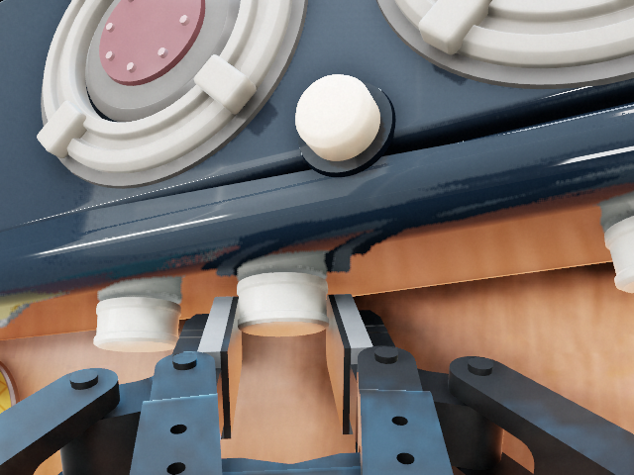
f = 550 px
The estimated depth of the spot at column 557, row 163 from the camera is 10.5 cm.
The photo places the spot at column 360, row 238 at a depth of 12.4 cm.
Looking through the camera, the spot at column 143, row 445 is about 7.8 cm away.
